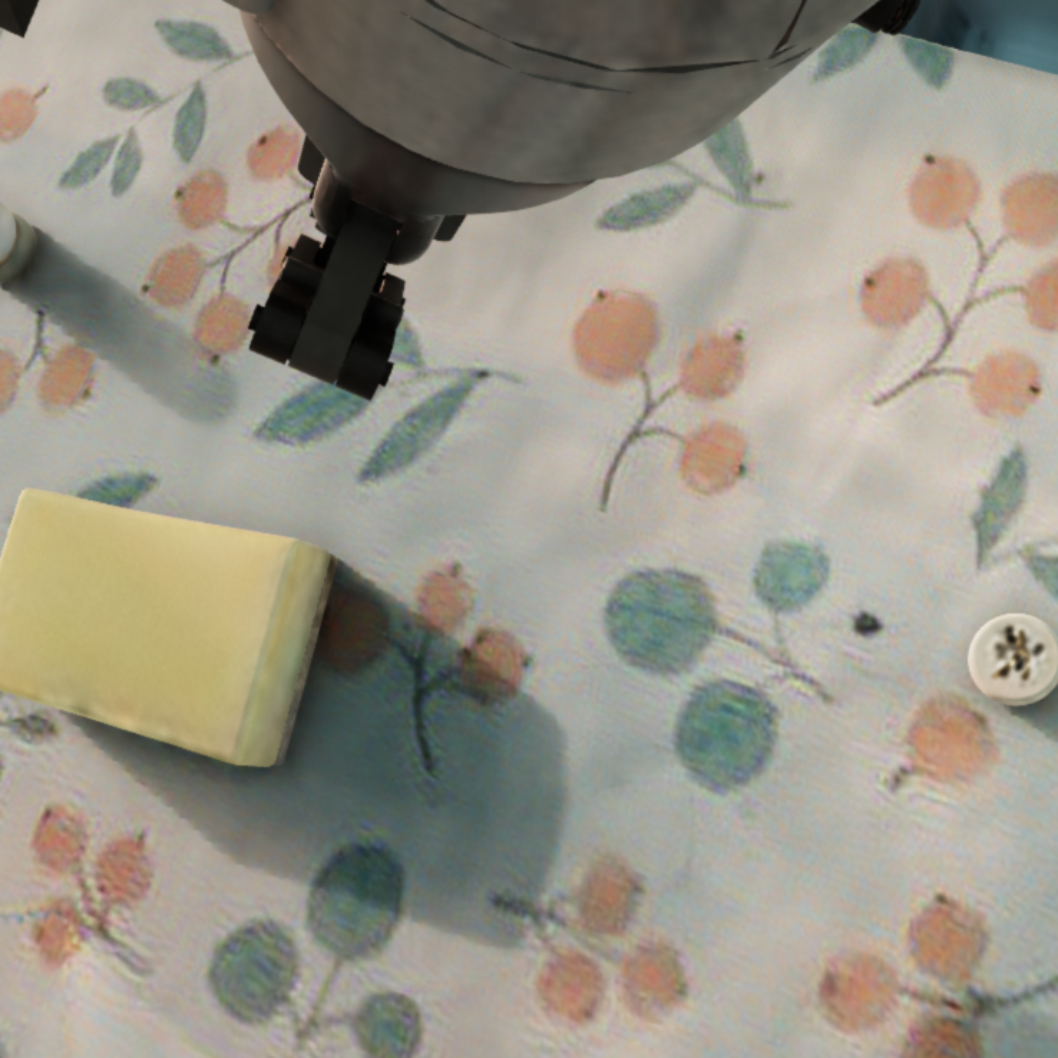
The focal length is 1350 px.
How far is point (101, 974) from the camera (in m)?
0.43
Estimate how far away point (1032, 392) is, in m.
0.38
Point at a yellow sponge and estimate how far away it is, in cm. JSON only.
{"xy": [240, 653], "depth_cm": 39.7}
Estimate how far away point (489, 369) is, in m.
0.42
